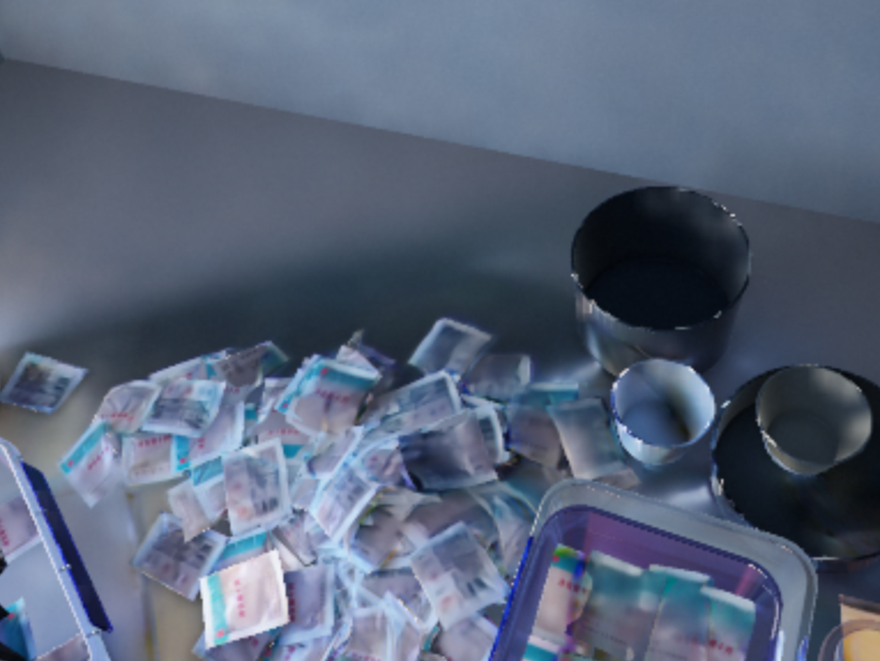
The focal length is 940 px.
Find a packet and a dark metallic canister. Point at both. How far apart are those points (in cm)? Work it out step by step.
Packet: at (450, 461), depth ≈ 112.2 cm
Dark metallic canister: at (657, 305), depth ≈ 124.8 cm
Gap in the image plane ≈ 33.4 cm
Depth gap = 124.8 - 112.2 = 12.6 cm
Distance = sqrt(gap in the image plane^2 + depth gap^2) = sqrt(33.4^2 + 12.6^2) = 35.7 cm
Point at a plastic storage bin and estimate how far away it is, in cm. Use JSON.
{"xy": [521, 606], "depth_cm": 93.5}
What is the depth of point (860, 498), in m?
1.067
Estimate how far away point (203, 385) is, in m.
1.286
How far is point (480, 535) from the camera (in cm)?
107.0
